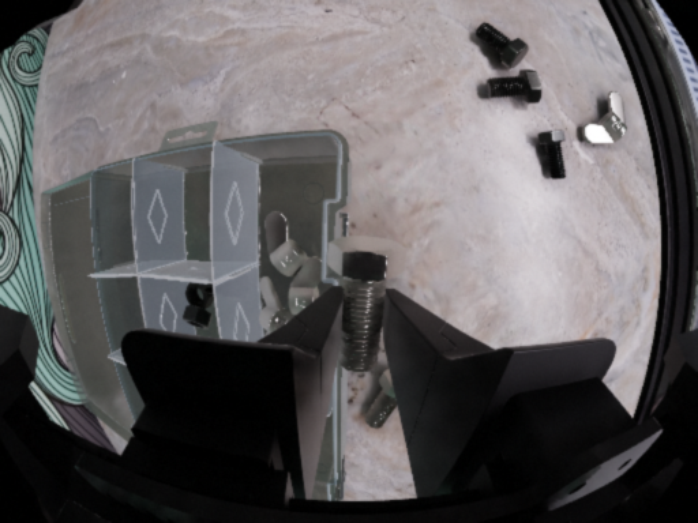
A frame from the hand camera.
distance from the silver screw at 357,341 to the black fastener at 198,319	14.3 centimetres
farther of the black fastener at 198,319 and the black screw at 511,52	the black fastener
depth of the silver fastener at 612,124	13.0 centimetres
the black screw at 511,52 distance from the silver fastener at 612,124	8.8 centimetres
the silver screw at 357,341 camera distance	10.2 centimetres
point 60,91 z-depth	20.9 centimetres
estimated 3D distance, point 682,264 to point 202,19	48.1 centimetres
